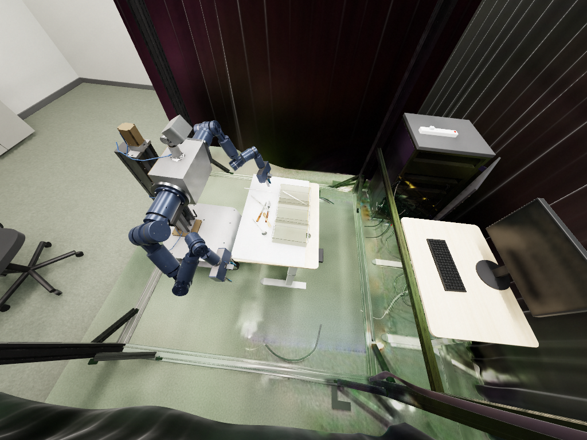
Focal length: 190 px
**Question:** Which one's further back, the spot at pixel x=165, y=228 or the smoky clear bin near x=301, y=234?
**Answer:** The smoky clear bin near x=301, y=234

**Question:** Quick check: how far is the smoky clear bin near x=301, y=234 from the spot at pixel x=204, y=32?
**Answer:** Approx. 218 cm

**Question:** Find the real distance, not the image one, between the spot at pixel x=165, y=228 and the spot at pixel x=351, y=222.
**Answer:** Approx. 196 cm

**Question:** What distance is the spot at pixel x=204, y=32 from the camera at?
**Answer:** Approx. 188 cm

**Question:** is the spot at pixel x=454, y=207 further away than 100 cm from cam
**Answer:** Yes

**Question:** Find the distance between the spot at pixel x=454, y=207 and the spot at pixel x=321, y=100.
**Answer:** Approx. 153 cm

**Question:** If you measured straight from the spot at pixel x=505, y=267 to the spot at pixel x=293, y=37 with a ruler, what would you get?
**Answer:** Approx. 226 cm

